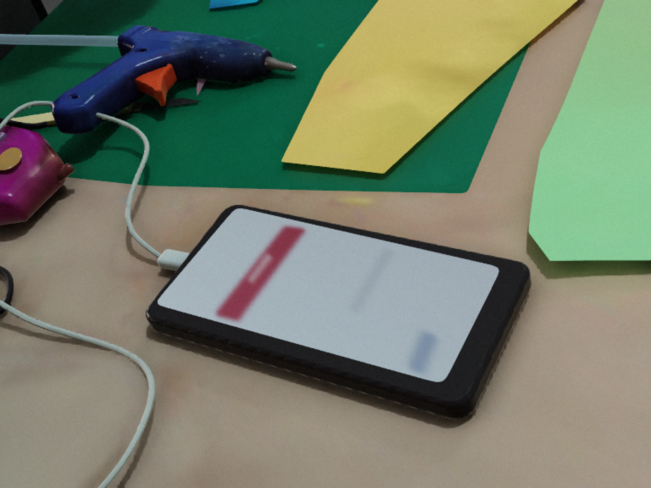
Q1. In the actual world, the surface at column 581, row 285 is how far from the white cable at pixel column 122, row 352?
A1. 8.2 inches or so.

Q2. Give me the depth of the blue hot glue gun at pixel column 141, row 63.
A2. Roughly 24.1 inches from the viewpoint.

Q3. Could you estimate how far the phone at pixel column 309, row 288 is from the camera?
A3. Estimated at 17.4 inches.

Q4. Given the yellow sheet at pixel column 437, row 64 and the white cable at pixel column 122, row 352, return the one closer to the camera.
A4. The white cable is in front.

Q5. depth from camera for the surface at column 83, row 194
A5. Somewhere near 22.4 inches.

